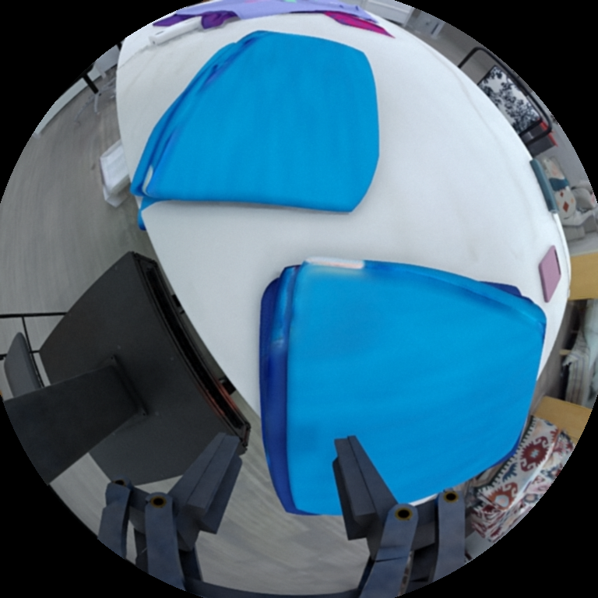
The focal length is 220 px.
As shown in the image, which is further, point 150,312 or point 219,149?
point 150,312

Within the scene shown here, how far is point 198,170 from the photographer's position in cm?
14.0

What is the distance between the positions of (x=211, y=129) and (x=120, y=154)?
51.27 inches

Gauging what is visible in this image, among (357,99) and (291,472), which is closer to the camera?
(291,472)

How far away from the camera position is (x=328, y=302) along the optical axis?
13.3 centimetres

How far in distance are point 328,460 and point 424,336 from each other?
11.4 centimetres

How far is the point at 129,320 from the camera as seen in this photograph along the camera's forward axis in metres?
0.399

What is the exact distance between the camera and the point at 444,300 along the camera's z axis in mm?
137

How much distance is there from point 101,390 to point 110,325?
16.6 cm

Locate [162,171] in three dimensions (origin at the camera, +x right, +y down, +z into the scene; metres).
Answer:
(-0.116, -0.108, 0.136)

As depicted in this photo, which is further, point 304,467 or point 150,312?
point 150,312

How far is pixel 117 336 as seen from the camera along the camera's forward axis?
0.392m

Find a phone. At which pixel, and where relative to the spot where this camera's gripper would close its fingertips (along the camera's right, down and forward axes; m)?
[541, 265], offset (0.433, -0.146, 0.098)

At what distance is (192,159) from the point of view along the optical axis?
0.138 meters

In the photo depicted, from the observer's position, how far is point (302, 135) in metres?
0.149

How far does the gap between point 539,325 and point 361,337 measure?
0.799 ft

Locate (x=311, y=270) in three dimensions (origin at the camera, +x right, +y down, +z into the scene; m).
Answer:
(0.008, -0.018, 0.134)

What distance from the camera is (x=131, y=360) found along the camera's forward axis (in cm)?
39.5
